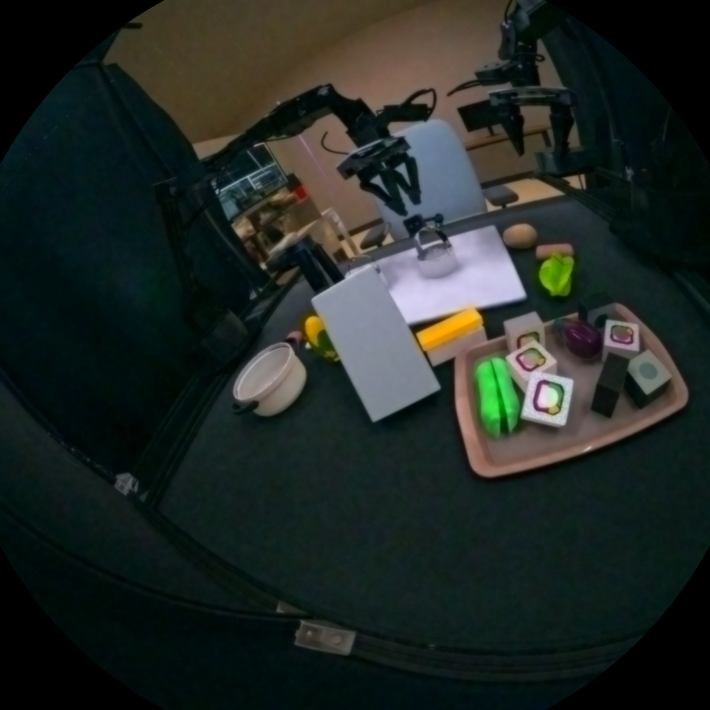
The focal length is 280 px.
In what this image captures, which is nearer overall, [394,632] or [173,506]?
[394,632]

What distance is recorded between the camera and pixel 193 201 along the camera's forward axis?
709mm

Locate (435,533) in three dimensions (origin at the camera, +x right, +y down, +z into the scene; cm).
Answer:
(6.2, 13.8, 17.8)

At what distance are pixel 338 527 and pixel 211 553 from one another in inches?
7.38

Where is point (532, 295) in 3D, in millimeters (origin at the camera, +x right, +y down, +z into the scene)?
(229, -77, 303)

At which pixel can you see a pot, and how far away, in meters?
[269, 371], 0.462 meters

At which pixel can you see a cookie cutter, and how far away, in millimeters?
(444, 258), 400 millimeters

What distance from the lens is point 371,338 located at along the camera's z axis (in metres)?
0.258

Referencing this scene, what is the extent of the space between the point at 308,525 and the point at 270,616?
11.5 centimetres

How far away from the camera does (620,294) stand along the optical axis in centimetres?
22.0

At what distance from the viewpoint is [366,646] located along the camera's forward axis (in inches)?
4.61

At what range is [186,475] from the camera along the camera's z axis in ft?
1.296

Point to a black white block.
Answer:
(638, 378)

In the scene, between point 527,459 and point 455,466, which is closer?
point 527,459

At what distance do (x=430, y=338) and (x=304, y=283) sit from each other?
585 mm

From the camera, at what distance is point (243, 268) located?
0.913m

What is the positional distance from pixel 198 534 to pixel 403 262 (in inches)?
23.30

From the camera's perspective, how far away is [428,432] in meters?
0.252

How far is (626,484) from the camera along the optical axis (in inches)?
4.58

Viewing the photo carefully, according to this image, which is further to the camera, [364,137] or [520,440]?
[364,137]
